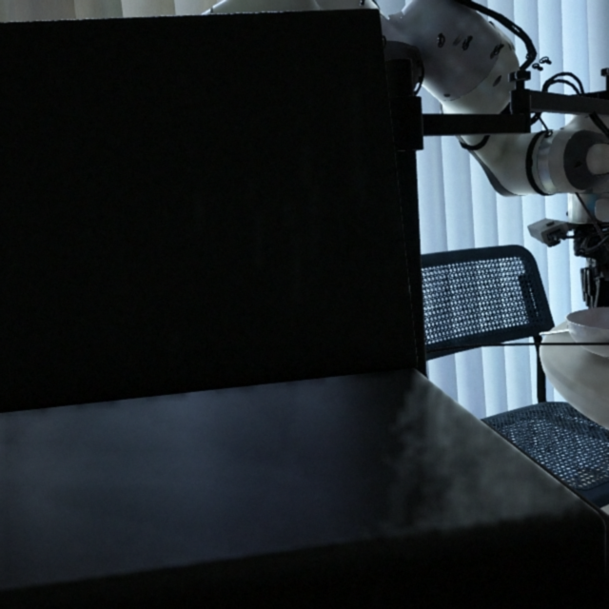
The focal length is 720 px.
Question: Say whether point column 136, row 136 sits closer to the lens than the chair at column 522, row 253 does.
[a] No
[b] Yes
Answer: [b]

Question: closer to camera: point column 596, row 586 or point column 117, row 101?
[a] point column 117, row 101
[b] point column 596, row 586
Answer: [b]

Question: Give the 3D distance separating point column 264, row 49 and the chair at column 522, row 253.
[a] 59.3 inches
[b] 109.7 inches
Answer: [a]

